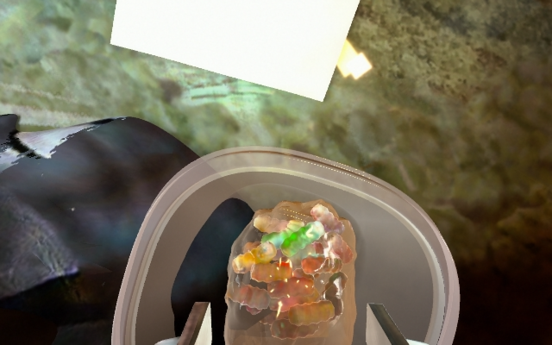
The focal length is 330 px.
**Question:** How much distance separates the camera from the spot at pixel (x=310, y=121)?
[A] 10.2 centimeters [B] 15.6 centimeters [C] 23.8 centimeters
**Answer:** C

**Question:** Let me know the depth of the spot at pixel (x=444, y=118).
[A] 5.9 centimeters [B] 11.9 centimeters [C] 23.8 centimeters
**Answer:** C

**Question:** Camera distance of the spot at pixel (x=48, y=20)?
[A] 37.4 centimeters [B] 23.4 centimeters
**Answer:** B

